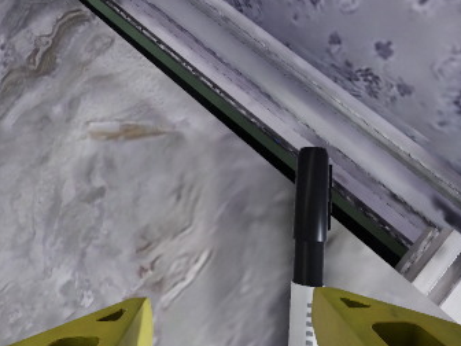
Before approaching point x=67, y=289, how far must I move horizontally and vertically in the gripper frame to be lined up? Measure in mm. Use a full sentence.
The in-plane displacement from the gripper axis to point x=67, y=289 amounts to 92 mm to the left and 66 mm down.
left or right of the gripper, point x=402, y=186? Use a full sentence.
Relative to the end effector, point x=402, y=186 falls on the right.
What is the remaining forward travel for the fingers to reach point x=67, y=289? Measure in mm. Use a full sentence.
Measured along the approach axis, the fingertips are short of point x=67, y=289 by 77 mm.
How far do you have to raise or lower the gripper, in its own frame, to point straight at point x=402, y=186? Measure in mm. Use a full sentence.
In gripper coordinates, the vertical correction needed to align with point x=402, y=186 is 26 mm down.
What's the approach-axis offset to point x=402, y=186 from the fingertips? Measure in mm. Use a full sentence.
The gripper's remaining advance to be level with point x=402, y=186 is 131 mm.
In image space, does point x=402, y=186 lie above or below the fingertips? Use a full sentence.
Point x=402, y=186 appears above the fingertips in the image.
